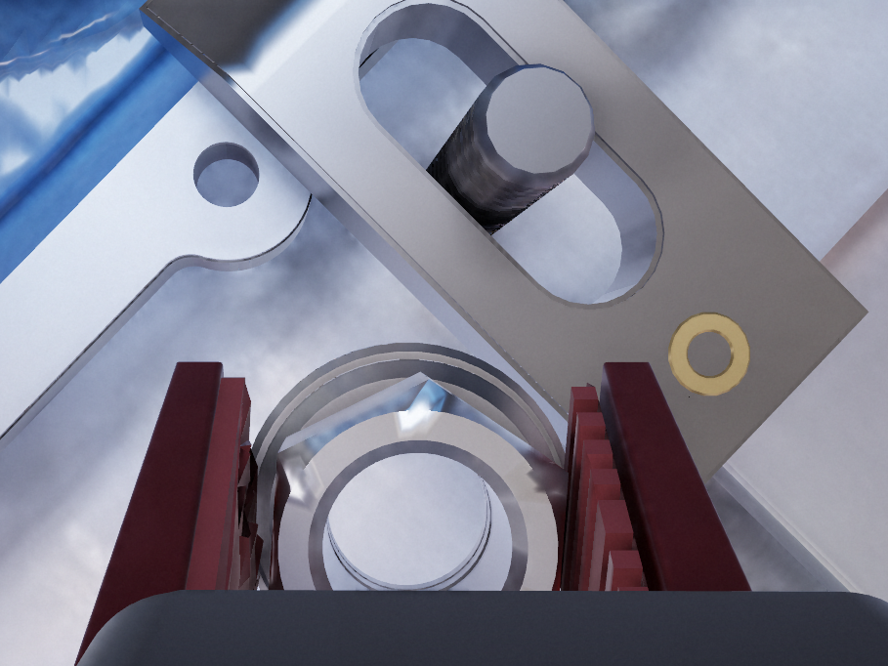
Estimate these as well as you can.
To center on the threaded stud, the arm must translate right.
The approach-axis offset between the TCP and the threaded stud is 55 mm.
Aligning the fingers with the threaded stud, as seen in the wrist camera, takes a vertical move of 9 mm up.
